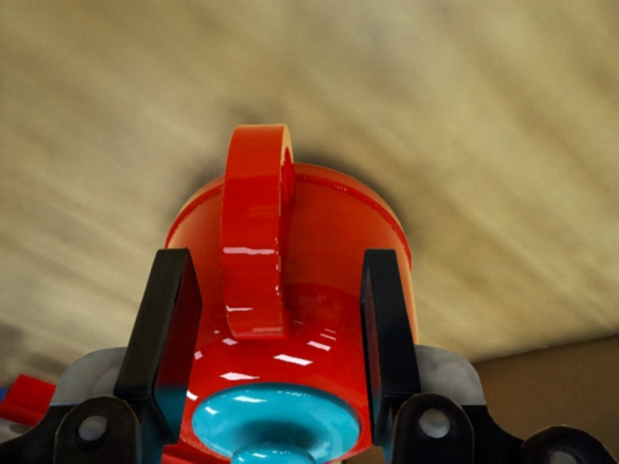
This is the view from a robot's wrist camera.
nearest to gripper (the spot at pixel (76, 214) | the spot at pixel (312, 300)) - the spot at pixel (312, 300)
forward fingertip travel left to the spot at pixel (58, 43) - 8 centimetres
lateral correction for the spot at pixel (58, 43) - left
